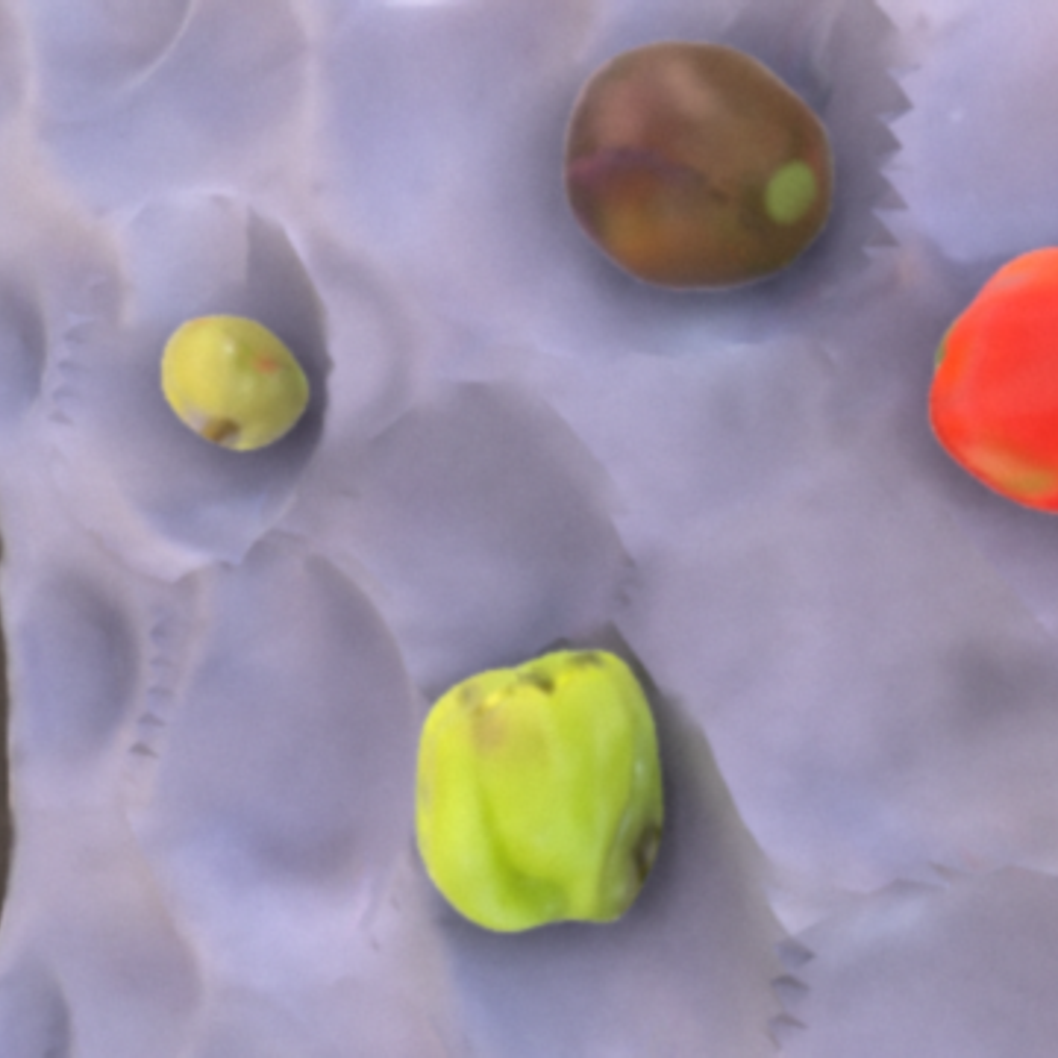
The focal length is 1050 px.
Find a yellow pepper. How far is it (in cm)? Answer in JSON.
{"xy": [251, 398], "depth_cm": 22.9}
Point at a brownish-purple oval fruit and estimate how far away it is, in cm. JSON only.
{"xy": [718, 160], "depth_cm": 16.4}
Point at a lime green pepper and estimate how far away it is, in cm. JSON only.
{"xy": [518, 833], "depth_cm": 17.5}
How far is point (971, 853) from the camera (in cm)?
15.6
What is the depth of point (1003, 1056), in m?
0.167
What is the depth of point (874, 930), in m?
0.167
